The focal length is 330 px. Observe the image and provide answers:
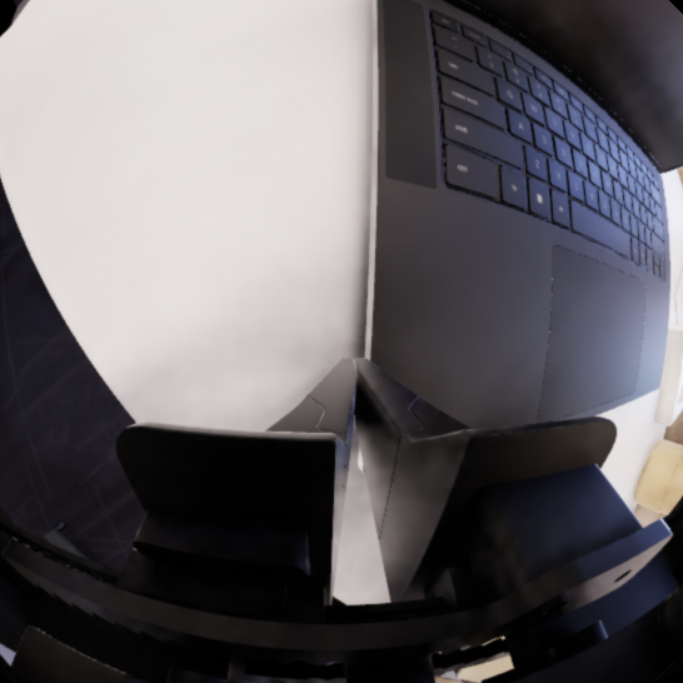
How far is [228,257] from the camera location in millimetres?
100

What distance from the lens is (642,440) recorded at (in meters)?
0.252

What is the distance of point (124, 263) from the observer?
0.089 m

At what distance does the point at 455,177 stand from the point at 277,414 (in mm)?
110

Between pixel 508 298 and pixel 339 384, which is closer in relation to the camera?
pixel 339 384

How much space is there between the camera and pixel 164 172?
8.8 cm

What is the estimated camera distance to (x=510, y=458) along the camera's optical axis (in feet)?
0.117

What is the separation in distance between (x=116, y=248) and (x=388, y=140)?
9.9 centimetres

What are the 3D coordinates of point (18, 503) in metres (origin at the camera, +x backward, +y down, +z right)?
(-0.618, 0.556, -1.101)

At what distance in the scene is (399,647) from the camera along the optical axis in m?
0.022

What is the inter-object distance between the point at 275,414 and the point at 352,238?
0.224 feet

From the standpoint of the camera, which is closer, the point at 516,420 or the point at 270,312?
the point at 270,312

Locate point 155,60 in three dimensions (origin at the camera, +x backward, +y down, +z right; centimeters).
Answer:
(-7.7, -10.7, -7.1)

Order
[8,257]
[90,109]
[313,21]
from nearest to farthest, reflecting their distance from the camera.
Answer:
1. [90,109]
2. [313,21]
3. [8,257]

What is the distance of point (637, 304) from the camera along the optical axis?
0.575 feet

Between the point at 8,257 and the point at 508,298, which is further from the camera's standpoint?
the point at 8,257

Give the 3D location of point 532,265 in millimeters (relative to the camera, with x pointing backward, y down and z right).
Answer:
(-127, -34, 86)

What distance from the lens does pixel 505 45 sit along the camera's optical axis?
11.0 cm

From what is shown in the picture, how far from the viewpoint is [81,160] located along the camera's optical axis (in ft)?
0.251

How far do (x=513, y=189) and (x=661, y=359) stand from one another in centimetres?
27.4

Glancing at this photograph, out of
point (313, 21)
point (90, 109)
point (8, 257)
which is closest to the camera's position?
point (90, 109)

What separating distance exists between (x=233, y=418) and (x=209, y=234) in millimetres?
63

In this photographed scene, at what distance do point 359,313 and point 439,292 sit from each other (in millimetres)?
30
